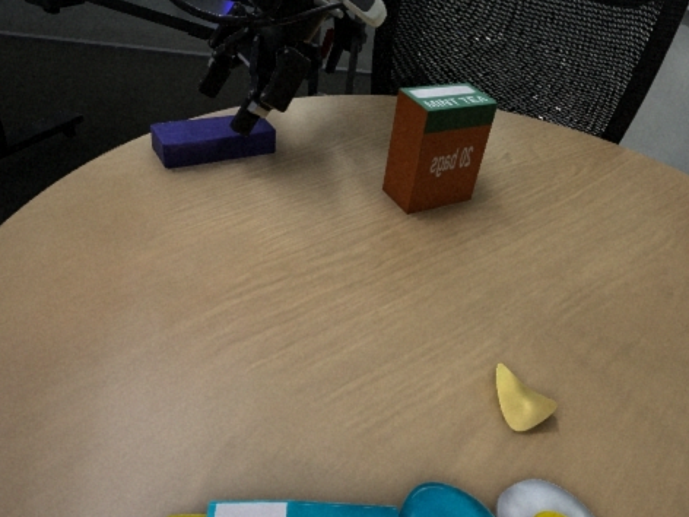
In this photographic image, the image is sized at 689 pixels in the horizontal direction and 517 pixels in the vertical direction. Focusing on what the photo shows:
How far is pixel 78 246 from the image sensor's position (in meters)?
0.498

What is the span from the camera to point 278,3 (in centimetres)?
50.8

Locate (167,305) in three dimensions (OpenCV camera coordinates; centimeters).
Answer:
(-13.7, 3.7, 45.5)

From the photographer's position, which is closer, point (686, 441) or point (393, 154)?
point (686, 441)

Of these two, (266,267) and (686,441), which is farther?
(266,267)

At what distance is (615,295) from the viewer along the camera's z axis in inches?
20.65

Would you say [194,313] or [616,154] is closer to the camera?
[194,313]

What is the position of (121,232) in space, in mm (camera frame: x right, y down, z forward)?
(-195, -23, 518)

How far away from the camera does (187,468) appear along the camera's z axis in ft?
1.153

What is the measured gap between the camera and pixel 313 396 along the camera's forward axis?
40.0 cm

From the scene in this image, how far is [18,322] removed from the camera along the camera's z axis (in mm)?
428

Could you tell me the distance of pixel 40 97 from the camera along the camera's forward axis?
2.231 metres

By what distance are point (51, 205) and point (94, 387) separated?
0.222 metres

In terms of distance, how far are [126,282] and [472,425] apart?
11.62 inches

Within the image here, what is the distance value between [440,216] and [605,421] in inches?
10.76

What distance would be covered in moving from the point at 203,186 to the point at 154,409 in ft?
0.893

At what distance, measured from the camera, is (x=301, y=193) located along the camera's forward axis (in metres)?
0.601
